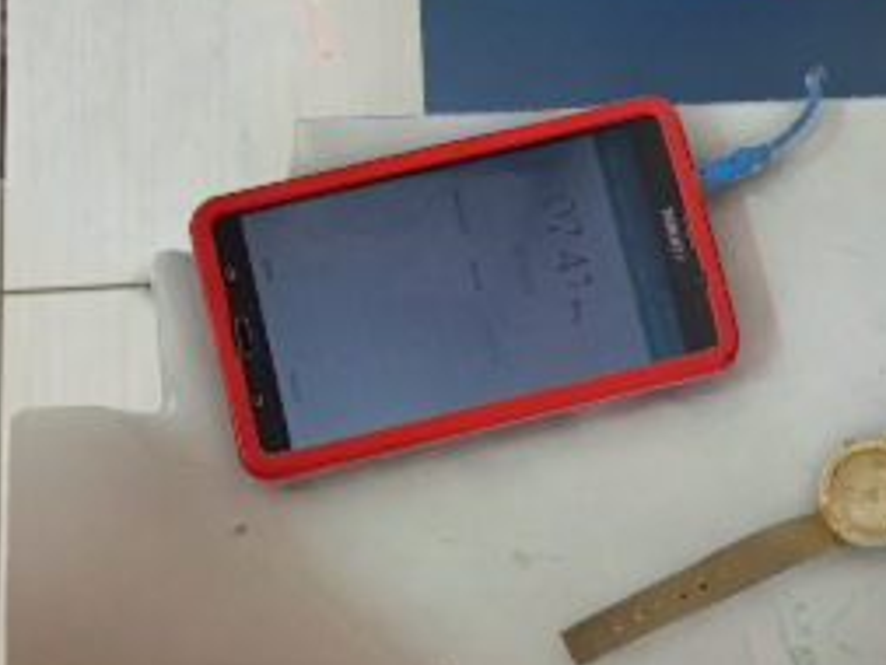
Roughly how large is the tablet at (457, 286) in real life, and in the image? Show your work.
True span ≈ 18.5 cm
Endpoints: (213, 347), (710, 225)
Span in the image = √((710 − 213)² + (347 − 225)²) = 512 px
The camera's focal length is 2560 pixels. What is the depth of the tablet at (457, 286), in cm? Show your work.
Distance = focal length × true span ÷ span in the image = 2560 × 18.5 ÷ 512 = 92.5 cm
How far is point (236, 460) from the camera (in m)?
0.93
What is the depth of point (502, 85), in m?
1.31
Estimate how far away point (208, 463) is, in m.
0.92
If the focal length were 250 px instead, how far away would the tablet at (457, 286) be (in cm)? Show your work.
Distance = focal length × true span ÷ span in the image = 250 × 18.5 ÷ 512 = 9.0 cm
